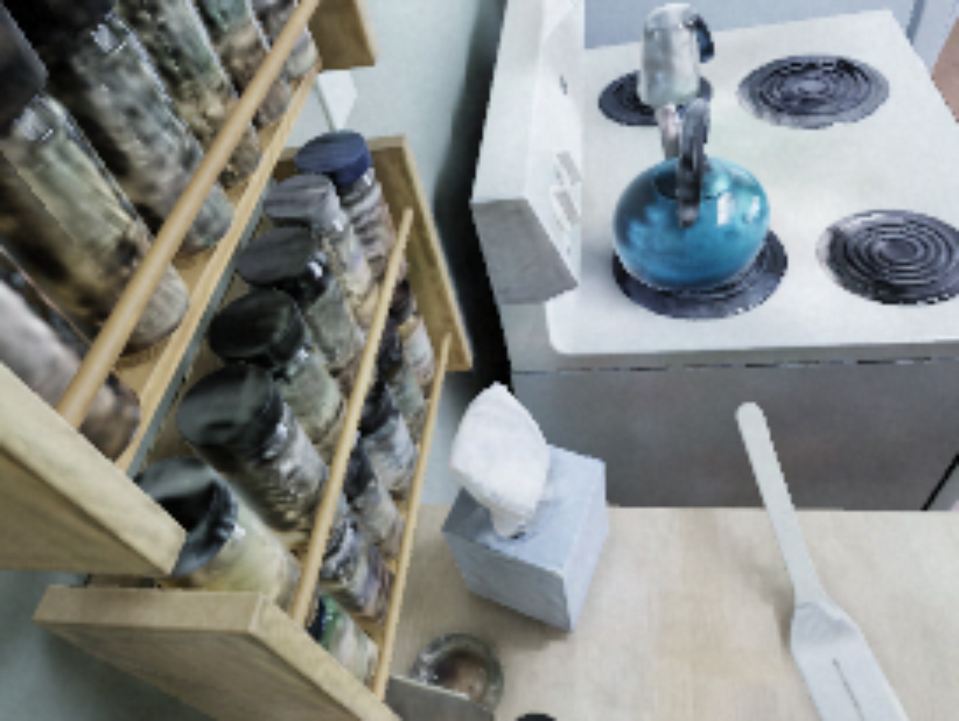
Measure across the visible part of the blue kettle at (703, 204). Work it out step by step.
Real size ≈ 17.3 cm
Edge pixels: (635, 175), (766, 231)
Size in the image = √((766 − 635)² + (231 − 175)²) = 142 px
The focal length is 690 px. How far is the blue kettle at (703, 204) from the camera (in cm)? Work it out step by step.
Distance from the camera = focal length × real size ÷ size in the image = 690 × 17.3 ÷ 142 = 84.1 cm
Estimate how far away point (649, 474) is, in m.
1.05
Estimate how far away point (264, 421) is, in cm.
29.7
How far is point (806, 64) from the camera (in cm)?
114.2
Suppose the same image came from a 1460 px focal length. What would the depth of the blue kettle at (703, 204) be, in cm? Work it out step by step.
Distance from the camera = focal length × real size ÷ size in the image = 1460 × 17.3 ÷ 142 = 177.9 cm
